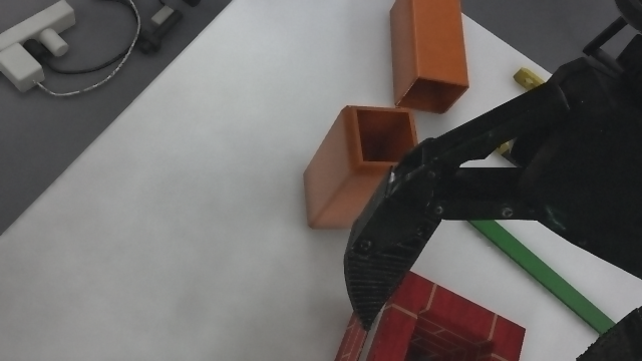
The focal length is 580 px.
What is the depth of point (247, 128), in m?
0.389
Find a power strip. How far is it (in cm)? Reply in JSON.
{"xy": [19, 69], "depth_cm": 112.6}
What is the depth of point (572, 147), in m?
0.186
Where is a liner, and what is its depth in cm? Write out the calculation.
Pixel: (413, 33)
Endpoints: (392, 58), (466, 54)
Span in the image = √((466 − 392)² + (58 − 54)²) = 74 px
Real span ≈ 5.6 cm
Distance = focal length × real span ÷ span in the image = 580 × 5.6 ÷ 74 = 43.9 cm
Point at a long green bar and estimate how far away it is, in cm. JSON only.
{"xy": [546, 275], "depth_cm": 40.2}
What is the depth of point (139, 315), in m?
0.325
